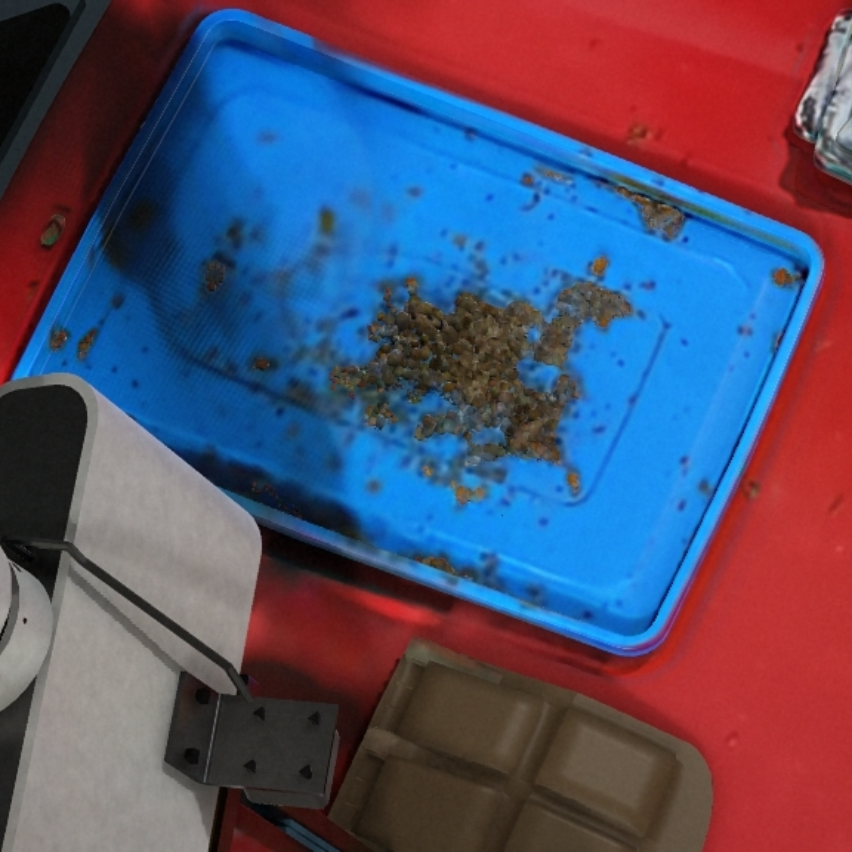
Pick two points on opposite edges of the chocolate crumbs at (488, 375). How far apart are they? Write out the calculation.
Real span ~ 2.2 cm
Edge pixels: (487, 402), (492, 335)
Span in pixels = sqrt((492 - 487)**2 + (402 - 335)**2) = 67 px
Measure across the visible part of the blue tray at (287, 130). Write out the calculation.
Real span ~ 23.2 cm
Edge pixels: (99, 203), (748, 465)
Span in pixels = sqrt((748 - 99)**2 + (465 - 203)**2) = 700 px
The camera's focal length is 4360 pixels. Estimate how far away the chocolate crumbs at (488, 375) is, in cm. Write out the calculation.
Depth = focal length * real span / span in pixels = 4360 * 2.2 / 67 = 143.2 cm
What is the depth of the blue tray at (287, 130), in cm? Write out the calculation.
Depth = focal length * real span / span in pixels = 4360 * 23.2 / 700 = 144.5 cm
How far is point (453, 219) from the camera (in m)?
1.441
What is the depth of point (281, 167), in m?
1.448
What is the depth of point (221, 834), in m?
1.241
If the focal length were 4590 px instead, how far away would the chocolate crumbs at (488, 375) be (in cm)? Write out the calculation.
Depth = focal length * real span / span in pixels = 4590 * 2.2 / 67 = 150.7 cm
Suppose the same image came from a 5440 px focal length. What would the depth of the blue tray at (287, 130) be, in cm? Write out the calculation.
Depth = focal length * real span / span in pixels = 5440 * 23.2 / 700 = 180.3 cm
